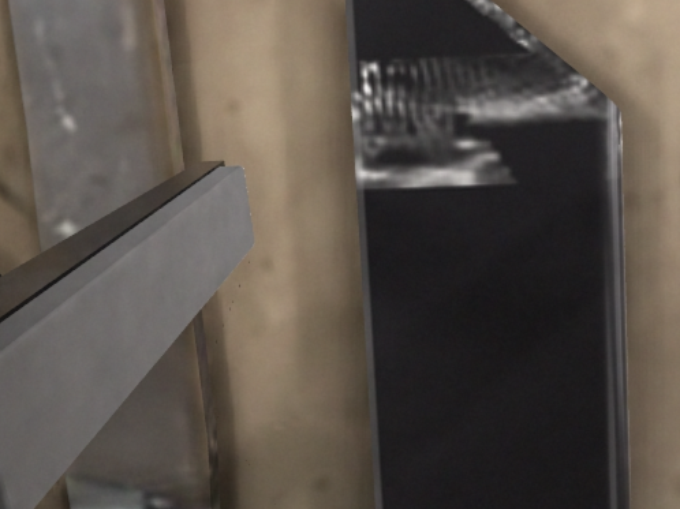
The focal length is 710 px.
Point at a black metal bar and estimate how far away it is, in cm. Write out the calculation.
Position in the image: (454, 299)
Edge pixels: (360, 264), (625, 248)
Apparent size = sqrt((625 - 360)^2 + (264 - 248)^2) = 265 px
Physical size: about 4.2 cm
Distance from the camera = focal length * physical size / apparent size = 710 * 4.2 / 265 = 11.3 cm
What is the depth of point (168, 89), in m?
0.124
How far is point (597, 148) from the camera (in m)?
0.109
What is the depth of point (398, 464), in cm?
11.5
